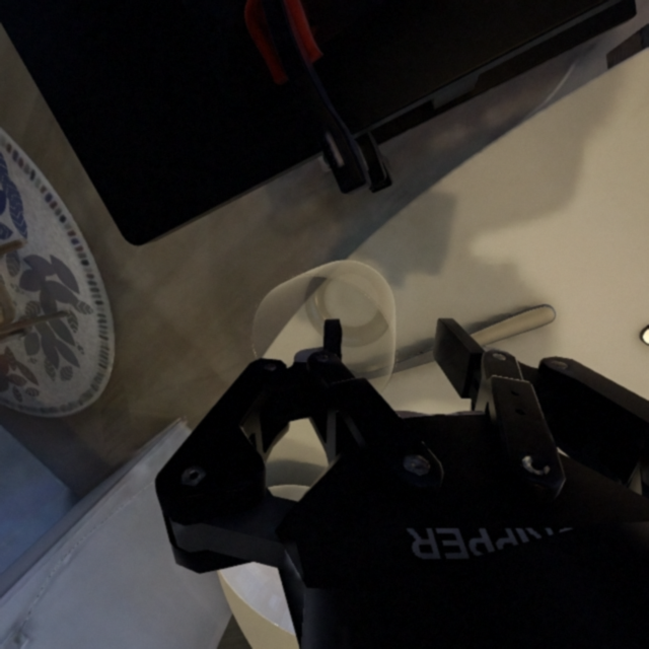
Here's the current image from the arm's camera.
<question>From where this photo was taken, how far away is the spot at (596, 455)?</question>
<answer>10.4 cm</answer>
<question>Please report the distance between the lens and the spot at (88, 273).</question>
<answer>129.8 cm</answer>
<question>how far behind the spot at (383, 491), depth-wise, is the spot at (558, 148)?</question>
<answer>9.3 cm</answer>
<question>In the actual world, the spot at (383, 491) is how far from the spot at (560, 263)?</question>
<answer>17.6 cm</answer>
